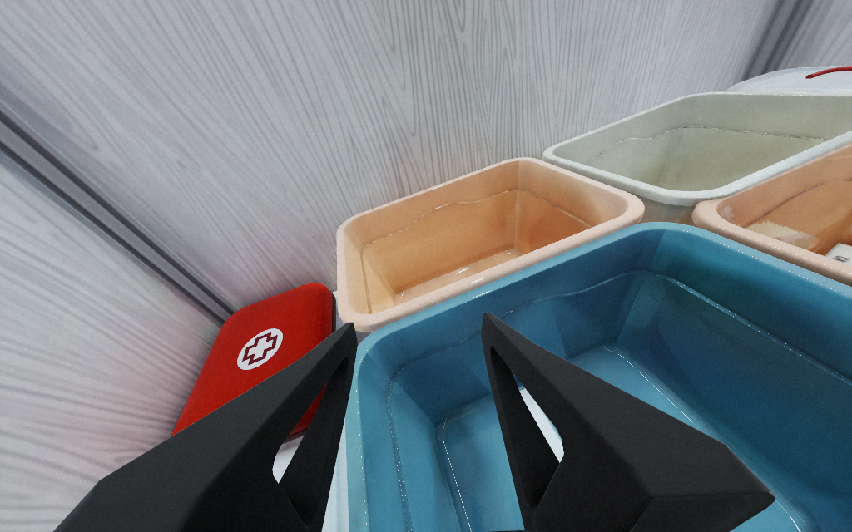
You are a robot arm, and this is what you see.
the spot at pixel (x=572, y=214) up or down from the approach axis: down
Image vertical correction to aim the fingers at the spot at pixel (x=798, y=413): down
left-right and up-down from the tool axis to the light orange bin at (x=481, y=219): right: 11.1 centimeters / down: 5.8 centimeters
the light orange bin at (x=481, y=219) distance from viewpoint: 43.8 centimeters
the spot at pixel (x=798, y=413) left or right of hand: right
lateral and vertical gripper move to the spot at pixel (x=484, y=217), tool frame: right: 11.7 centimeters / down: 5.5 centimeters
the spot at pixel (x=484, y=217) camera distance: 43.9 centimeters
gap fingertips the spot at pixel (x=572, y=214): 31.0 centimeters
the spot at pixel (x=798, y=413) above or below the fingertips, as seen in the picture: below
